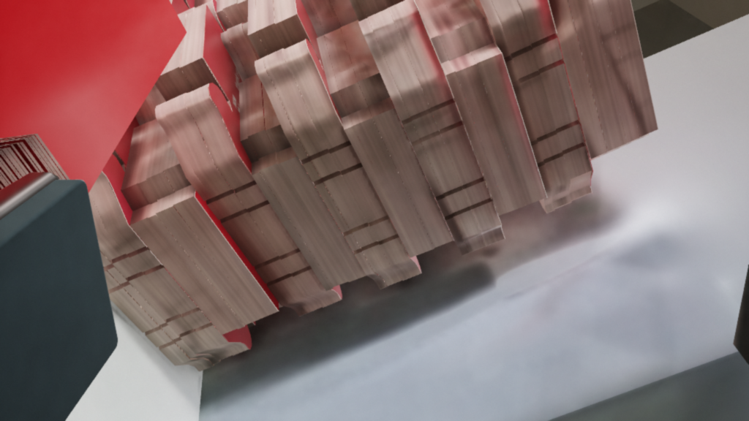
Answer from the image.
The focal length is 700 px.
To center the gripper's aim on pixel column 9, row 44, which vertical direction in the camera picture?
I'd say up.
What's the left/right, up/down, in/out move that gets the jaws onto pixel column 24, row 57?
88 mm to the left, 7 mm up and 84 mm forward in the hand's frame.
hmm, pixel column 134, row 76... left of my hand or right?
Left!
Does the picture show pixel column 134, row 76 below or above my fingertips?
Pixel column 134, row 76 appears above the fingertips in the picture.
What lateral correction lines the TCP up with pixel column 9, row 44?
About 89 mm to the left.
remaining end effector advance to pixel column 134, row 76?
Still 139 mm.
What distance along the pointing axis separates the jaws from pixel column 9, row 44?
Pixel column 9, row 44 is 80 mm ahead.
